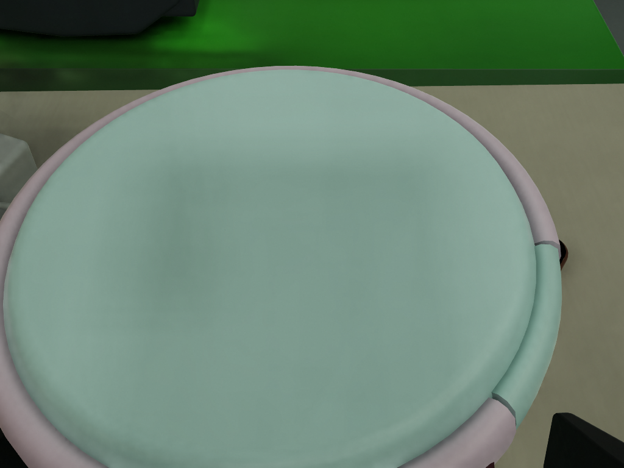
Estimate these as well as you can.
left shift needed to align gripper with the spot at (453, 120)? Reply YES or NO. NO
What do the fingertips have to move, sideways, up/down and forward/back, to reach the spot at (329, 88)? Right 0 in / up 2 in / forward 1 in
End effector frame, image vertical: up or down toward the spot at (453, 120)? Up
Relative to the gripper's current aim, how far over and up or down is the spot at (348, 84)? Right 0 in / up 2 in
